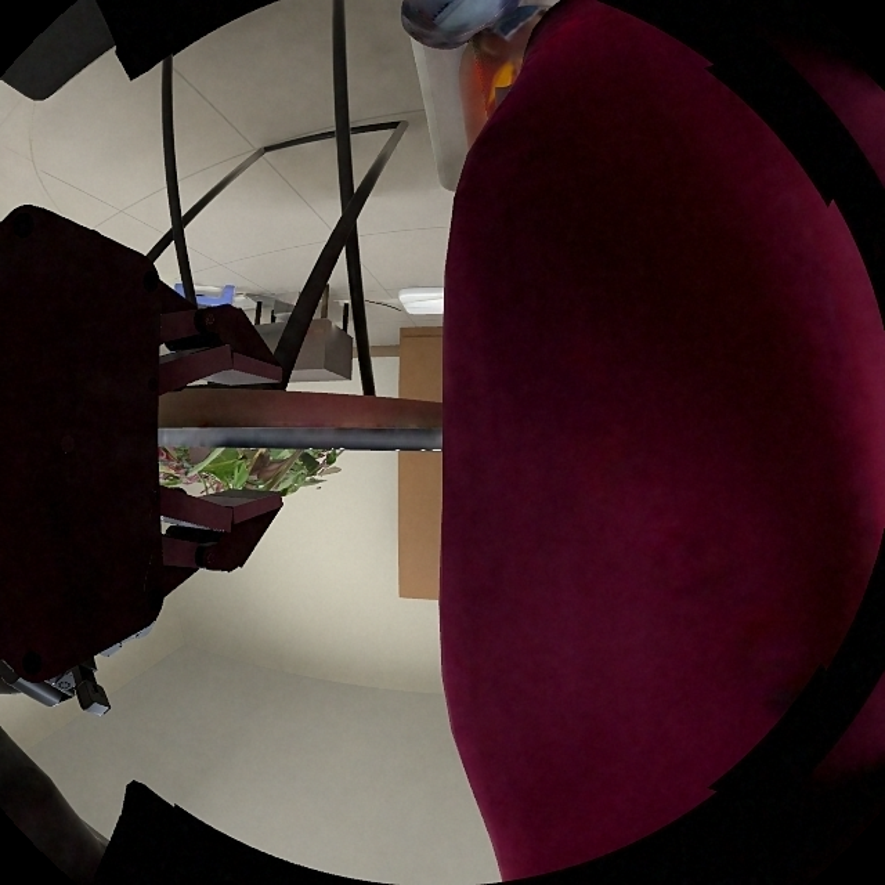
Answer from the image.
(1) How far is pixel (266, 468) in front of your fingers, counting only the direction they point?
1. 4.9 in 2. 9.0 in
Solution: 2. 9.0 in
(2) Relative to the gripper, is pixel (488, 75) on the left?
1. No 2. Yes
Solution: 1. No
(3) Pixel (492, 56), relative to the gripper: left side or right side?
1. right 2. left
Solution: 1. right
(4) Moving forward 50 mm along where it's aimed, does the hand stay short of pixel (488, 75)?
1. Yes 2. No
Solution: 1. Yes
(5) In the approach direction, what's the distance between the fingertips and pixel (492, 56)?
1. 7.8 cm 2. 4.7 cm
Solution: 1. 7.8 cm
